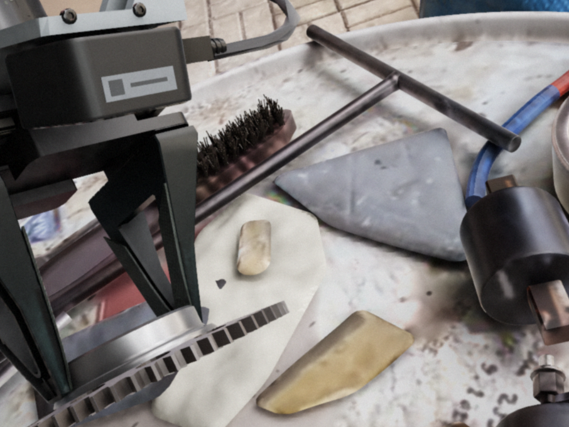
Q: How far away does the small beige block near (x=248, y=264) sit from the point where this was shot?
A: about 15.0 in
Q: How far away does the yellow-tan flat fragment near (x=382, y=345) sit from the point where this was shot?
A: about 12.9 in
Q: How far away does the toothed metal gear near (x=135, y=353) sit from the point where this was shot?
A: about 9.8 in
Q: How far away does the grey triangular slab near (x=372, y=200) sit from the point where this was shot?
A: about 15.6 in
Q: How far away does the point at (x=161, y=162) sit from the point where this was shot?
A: about 11.2 in
